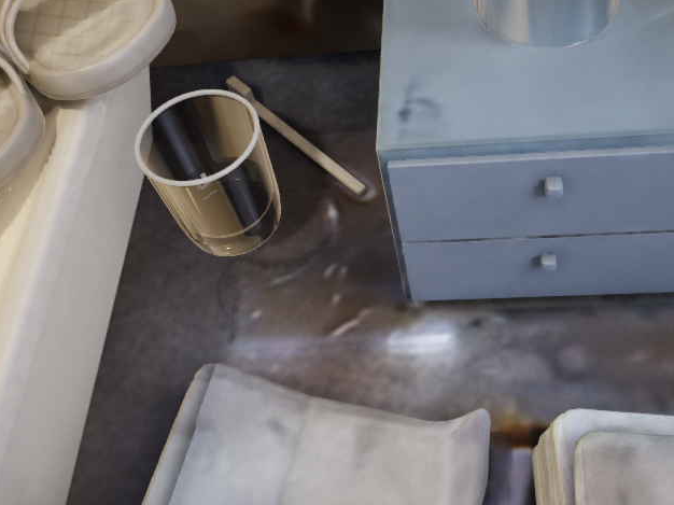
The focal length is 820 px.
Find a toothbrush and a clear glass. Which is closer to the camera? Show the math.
Toothbrush: at (264, 112), depth ≈ 59.6 cm
Clear glass: at (212, 190), depth ≈ 46.7 cm
Compare the depths: 46.7 < 59.6
Answer: clear glass
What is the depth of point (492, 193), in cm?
40.0
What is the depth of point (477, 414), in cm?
41.8
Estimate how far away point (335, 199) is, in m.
0.549
